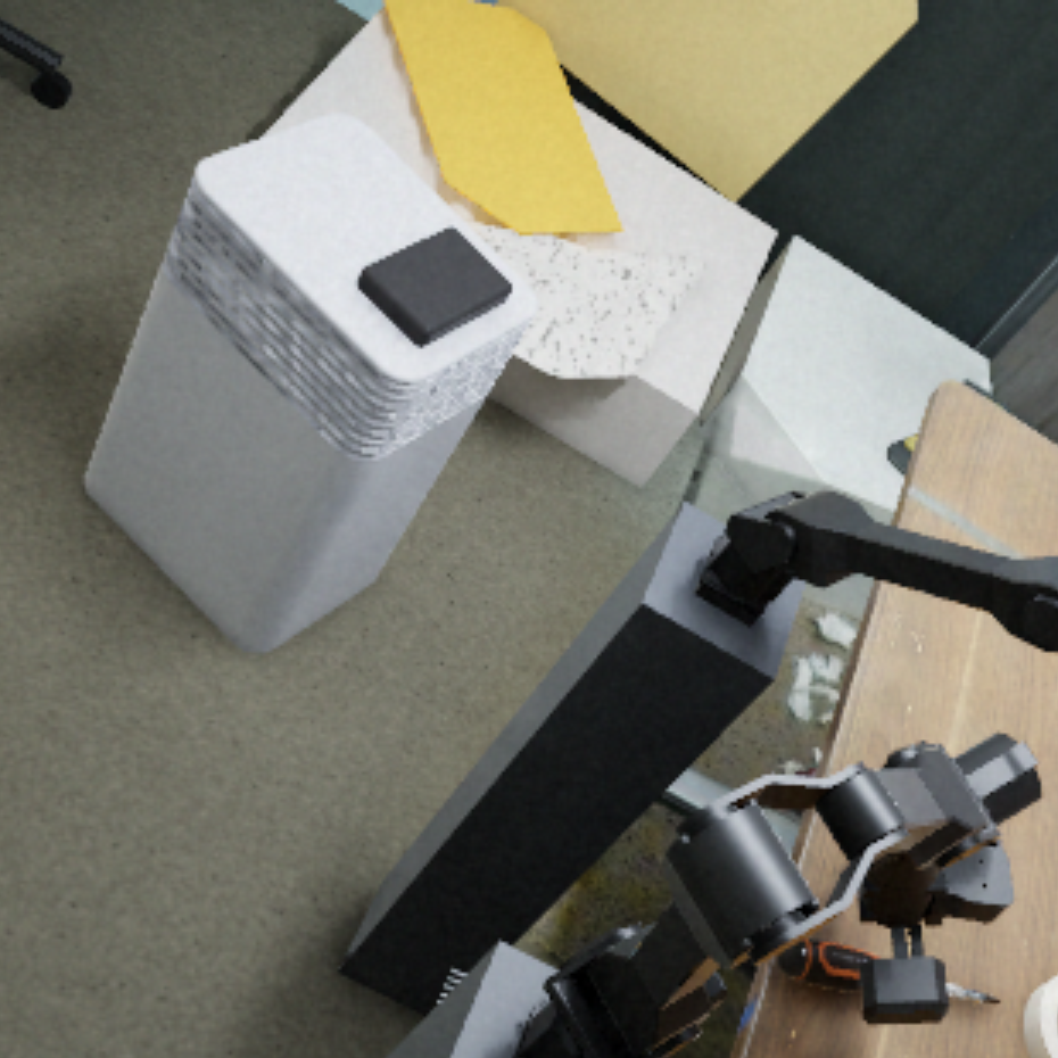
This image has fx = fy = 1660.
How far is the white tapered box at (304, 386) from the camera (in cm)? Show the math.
Real size: about 41.6 cm
Edges: (150, 293), (441, 470)
Apparent size = sqrt((441 - 150)^2 + (470 - 293)^2) = 341 px
Depth = focal length * real size / apparent size = 1660 * 41.6 / 341 = 202.5 cm
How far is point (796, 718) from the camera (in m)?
2.68
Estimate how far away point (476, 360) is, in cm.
197.1
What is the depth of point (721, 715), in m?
1.55
